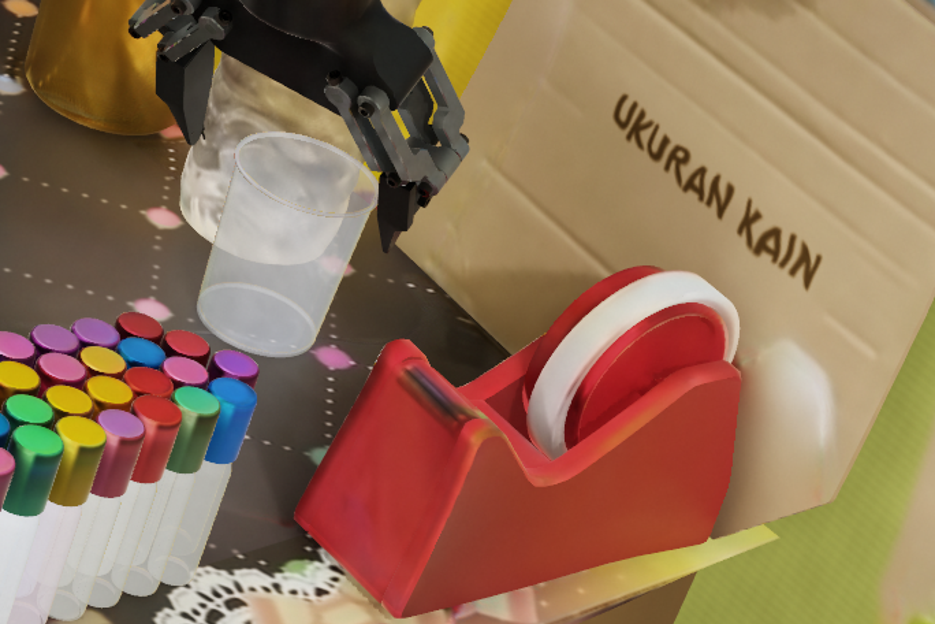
the red tape dispenser located at (x=552, y=481) z-depth (cm) ... 118.0
the red tape dispenser located at (x=552, y=481) / the small clear cup located at (x=301, y=236) distance (cm) ... 14.8
width across the small clear cup located at (x=301, y=236) (cm) ... 5.1
